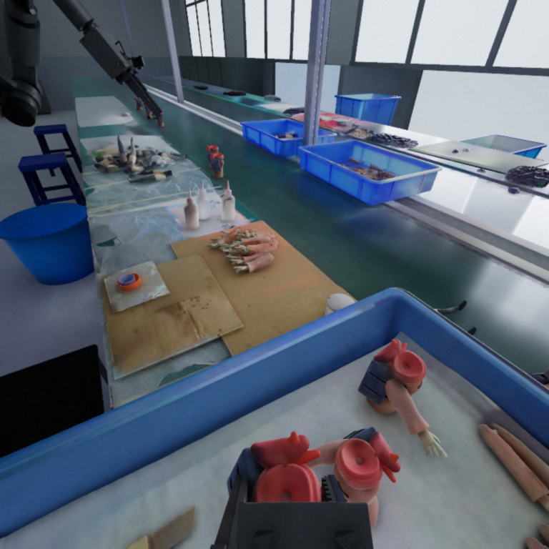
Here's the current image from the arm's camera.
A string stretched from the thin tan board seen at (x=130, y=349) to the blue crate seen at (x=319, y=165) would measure 85 cm.
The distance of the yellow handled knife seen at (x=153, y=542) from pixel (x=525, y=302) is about 66 cm.
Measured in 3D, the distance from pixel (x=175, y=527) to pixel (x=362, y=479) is 17 cm.
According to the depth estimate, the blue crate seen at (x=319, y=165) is 101 cm from the camera.
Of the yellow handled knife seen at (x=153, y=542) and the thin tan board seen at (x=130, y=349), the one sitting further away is the thin tan board.
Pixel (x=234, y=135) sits 160 cm from the camera.
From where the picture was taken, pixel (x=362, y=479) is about 21 cm away.
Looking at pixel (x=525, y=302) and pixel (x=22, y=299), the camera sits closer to pixel (x=525, y=302).
